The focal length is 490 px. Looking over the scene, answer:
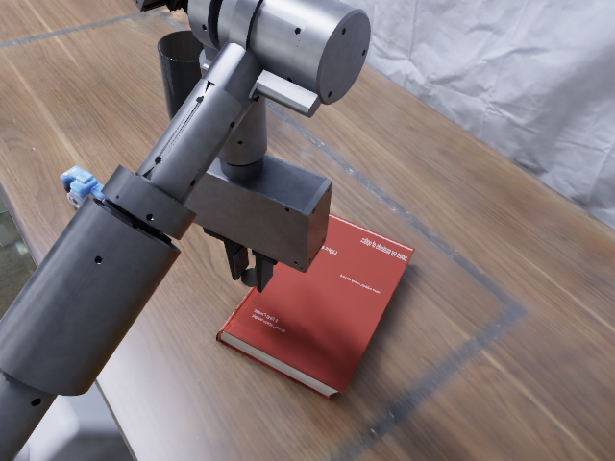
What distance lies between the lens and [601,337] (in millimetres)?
638

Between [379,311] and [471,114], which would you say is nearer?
[379,311]

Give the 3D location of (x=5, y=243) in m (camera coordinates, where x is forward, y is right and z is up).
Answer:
(1.736, -1.076, -0.046)

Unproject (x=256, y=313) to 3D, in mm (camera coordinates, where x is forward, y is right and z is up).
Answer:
(584, -62, -100)

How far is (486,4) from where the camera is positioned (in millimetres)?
785

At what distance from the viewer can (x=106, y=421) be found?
102.8 centimetres

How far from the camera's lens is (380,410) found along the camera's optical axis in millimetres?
554

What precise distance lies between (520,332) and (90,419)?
33.02 inches

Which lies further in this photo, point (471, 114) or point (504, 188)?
point (471, 114)

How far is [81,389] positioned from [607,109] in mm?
780

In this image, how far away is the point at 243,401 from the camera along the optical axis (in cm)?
54.9

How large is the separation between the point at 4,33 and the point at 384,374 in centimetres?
105.8

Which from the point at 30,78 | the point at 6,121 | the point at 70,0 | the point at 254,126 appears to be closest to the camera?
the point at 254,126

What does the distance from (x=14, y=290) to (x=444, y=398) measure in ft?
5.09

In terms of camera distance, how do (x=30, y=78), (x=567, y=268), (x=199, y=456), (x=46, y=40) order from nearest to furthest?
(x=199, y=456) → (x=567, y=268) → (x=30, y=78) → (x=46, y=40)

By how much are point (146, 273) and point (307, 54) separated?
0.469ft

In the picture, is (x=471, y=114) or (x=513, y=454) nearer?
(x=513, y=454)

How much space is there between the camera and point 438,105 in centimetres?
95.4

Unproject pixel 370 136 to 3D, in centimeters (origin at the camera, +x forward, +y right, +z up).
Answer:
(89.1, 11.5, 17.1)

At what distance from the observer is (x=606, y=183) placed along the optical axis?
77.3 centimetres

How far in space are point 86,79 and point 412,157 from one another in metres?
0.64

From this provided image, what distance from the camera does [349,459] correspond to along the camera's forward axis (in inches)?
20.32

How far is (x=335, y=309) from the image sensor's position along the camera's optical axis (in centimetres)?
59.5
